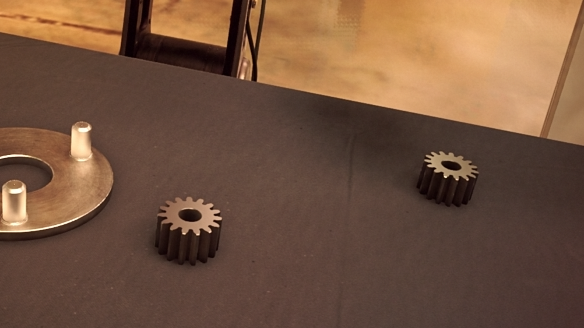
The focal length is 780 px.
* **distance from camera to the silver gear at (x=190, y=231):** 493 millimetres
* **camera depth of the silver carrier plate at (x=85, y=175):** 564 millimetres
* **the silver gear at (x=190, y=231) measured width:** 42 millimetres
